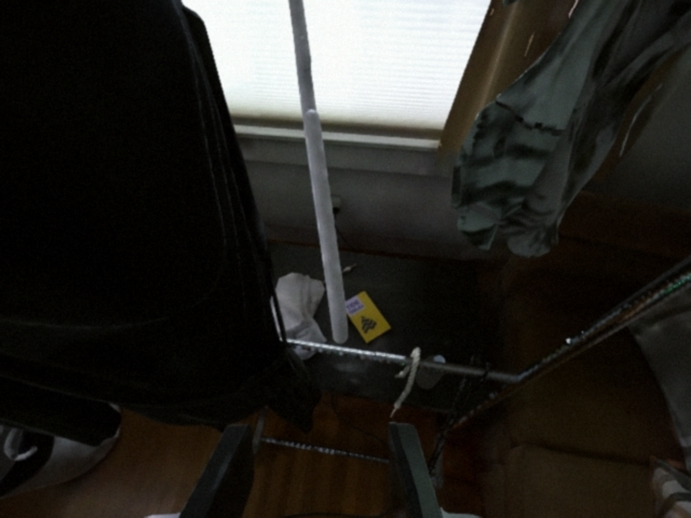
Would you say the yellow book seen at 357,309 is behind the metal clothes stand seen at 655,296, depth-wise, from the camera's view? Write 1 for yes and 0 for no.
1

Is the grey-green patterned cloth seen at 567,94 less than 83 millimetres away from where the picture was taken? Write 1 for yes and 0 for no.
0

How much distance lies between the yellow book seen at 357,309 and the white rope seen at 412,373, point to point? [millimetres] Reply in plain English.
The yellow book seen at 357,309 and the white rope seen at 412,373 are 534 millimetres apart.

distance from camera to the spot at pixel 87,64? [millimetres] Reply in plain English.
In camera coordinates, the spot at pixel 87,64 has a depth of 253 millimetres.

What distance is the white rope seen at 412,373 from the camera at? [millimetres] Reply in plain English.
The white rope seen at 412,373 lies at roughly 687 millimetres from the camera.

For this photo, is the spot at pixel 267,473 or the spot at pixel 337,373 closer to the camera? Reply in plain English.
Looking at the spot at pixel 267,473 and the spot at pixel 337,373, the camera sits closer to the spot at pixel 337,373.

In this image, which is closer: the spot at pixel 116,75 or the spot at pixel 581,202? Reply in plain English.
Of the spot at pixel 116,75 and the spot at pixel 581,202, the shallower in depth is the spot at pixel 116,75.

